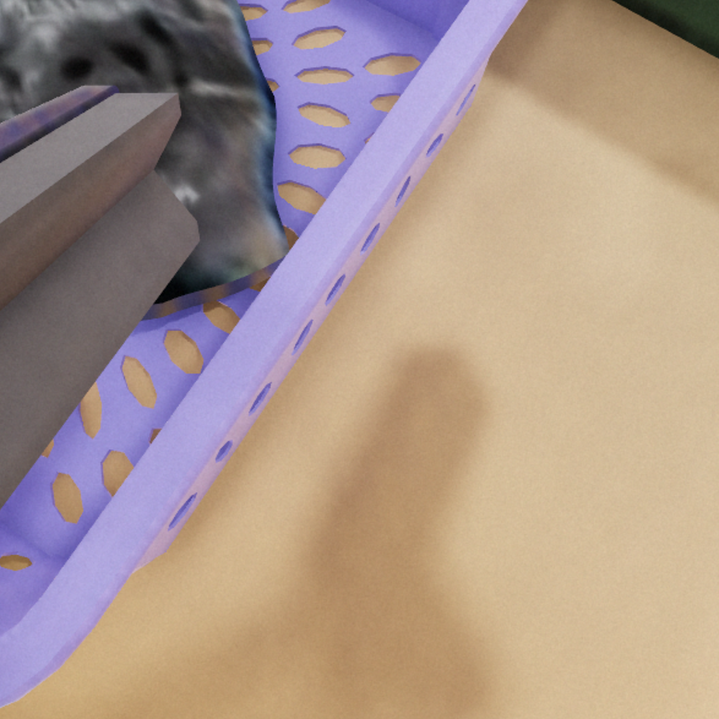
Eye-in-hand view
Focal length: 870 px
Relative to where the gripper currently aims, the surface at (x=28, y=47) lies 9.0 centimetres left and 0.2 centimetres up.
The image puts the surface at (x=28, y=47) at a depth of 17.9 centimetres.
